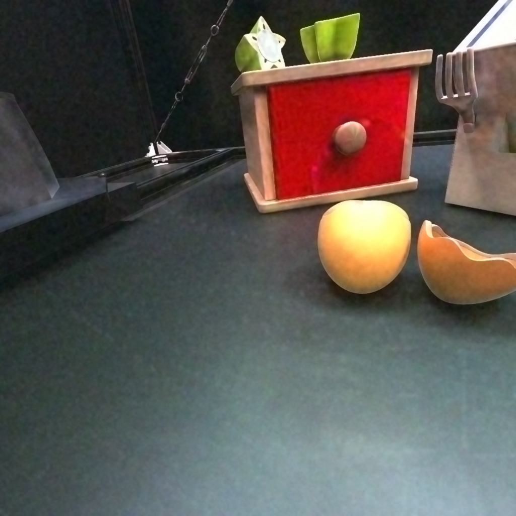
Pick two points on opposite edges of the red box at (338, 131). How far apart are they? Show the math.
True span ≈ 15.5 cm
Edges: (244, 143), (414, 123)
Apparent span = √((414 − 244)² + (143 − 123)²) = 171 px
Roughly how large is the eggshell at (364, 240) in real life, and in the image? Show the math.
True span ≈ 4.1 cm
Edges: (363, 293), (365, 200)
Apparent span = √((365 − 363)² + (293 − 200)²) = 93 px
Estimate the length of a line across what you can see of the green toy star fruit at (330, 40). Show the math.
True span ≈ 4.5 cm
Edges: (302, 46), (357, 35)
Apparent span = √((357 − 302)² + (46 − 35)²) = 56 px
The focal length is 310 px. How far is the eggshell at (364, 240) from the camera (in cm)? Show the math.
Distance from the camera = focal length × true span / apparent span = 310 × 4.1 / 93 = 13.7 cm
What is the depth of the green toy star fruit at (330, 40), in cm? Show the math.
Distance from the camera = focal length × true span / apparent span = 310 × 4.5 / 56 = 24.9 cm
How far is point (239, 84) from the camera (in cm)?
25.4
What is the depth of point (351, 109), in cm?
24.3
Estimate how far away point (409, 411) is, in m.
0.091
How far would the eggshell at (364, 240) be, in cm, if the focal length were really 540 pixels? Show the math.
Distance from the camera = focal length × true span / apparent span = 540 × 4.1 / 93 = 23.8 cm
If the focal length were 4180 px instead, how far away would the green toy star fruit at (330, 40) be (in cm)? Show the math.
Distance from the camera = focal length × true span / apparent span = 4180 × 4.5 / 56 = 335.9 cm
